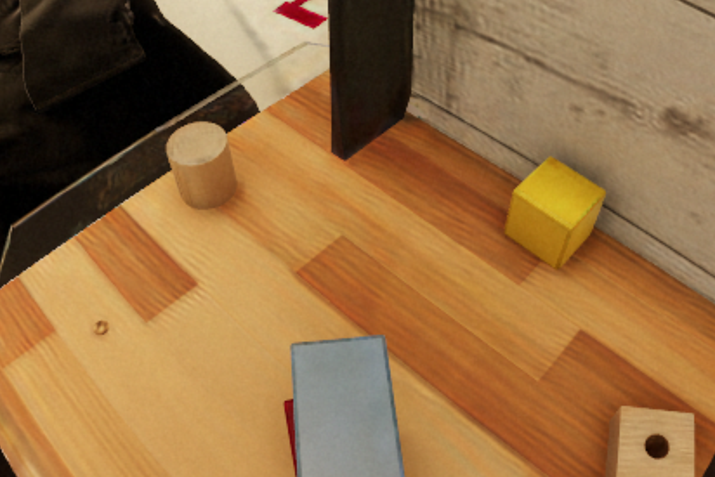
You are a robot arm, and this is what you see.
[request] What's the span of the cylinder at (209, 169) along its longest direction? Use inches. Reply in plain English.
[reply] Around 1.6 inches, longest side.
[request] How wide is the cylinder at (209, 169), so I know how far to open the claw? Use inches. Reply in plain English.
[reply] Somewhere near 1.0 inches.
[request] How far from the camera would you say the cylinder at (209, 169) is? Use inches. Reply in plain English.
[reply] Its depth is about 11.0 inches.
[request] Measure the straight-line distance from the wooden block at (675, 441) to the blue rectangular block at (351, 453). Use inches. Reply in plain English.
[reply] Estimated: 4.8 inches.
